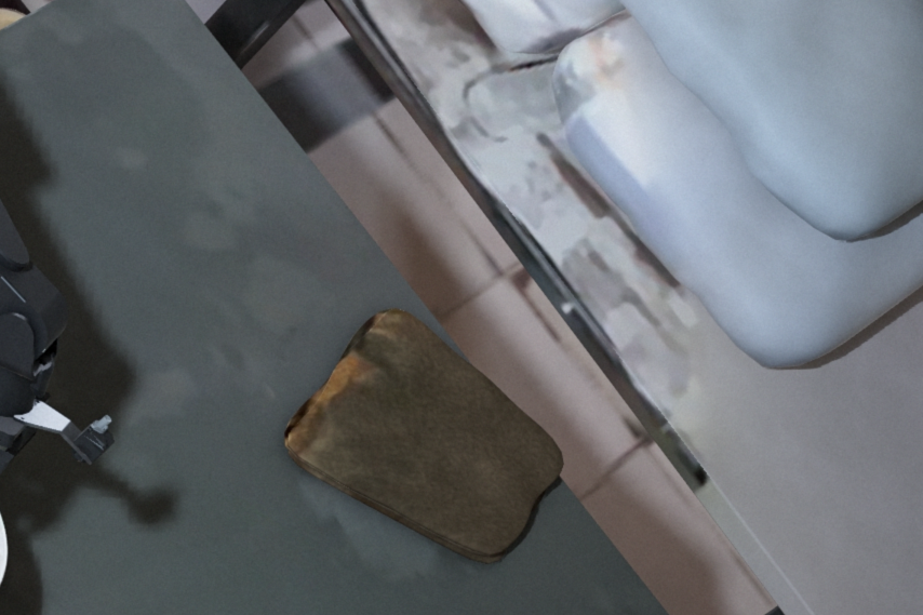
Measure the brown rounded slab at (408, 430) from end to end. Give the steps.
Physical size: about 25.4 cm
Opposite edges: (331, 372), (527, 520)
Size in the image = sqrt((527 - 331)^2 + (520 - 372)^2) = 246 px
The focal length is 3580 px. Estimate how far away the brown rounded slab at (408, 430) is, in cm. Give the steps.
Distance = focal length * physical size / size in the image = 3580 * 25.4 / 246 = 369.6 cm
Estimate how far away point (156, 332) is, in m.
3.572
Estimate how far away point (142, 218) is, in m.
3.631
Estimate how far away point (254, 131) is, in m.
3.765
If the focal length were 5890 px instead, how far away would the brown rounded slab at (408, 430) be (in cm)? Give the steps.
Distance = focal length * physical size / size in the image = 5890 * 25.4 / 246 = 608.2 cm
